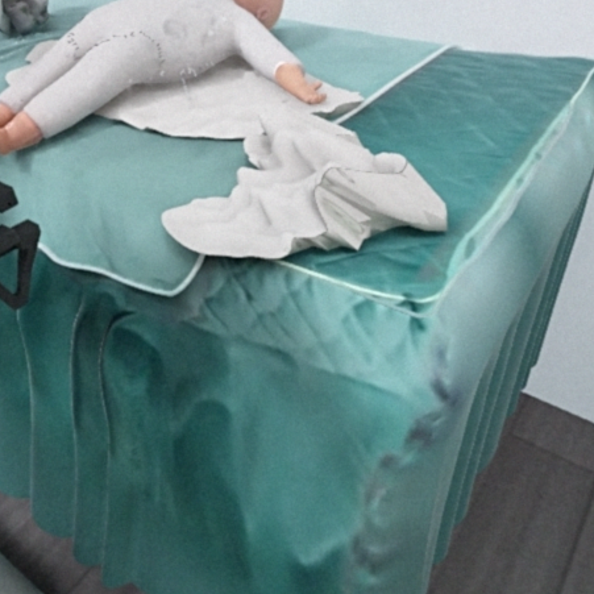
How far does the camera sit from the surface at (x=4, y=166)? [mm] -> 657 millimeters
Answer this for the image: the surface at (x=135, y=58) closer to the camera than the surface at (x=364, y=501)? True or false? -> false
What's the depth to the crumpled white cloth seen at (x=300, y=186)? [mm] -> 511 millimeters
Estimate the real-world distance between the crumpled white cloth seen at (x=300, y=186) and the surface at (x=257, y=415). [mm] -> 216 millimeters
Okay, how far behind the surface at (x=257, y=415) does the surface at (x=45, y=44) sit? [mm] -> 338 millimeters
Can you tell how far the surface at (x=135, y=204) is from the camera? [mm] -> 563 millimeters
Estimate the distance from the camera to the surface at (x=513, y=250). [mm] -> 517 millimeters
